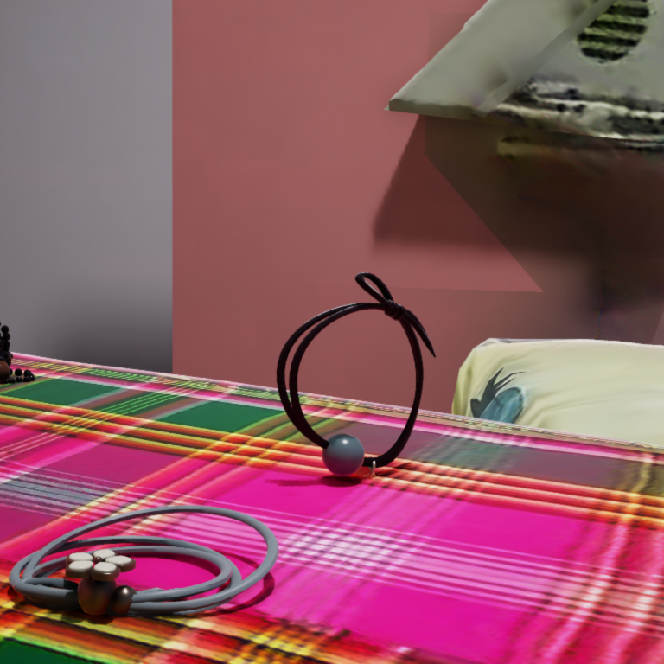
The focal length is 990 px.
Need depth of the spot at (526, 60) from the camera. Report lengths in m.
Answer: 1.00 metres
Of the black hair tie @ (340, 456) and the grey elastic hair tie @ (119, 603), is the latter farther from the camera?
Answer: No
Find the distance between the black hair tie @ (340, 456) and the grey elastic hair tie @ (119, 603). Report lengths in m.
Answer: 0.11 metres
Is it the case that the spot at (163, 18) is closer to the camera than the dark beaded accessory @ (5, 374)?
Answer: No
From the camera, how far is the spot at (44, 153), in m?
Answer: 2.07 metres
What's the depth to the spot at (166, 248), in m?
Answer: 2.09 metres
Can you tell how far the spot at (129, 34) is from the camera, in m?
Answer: 2.02 metres
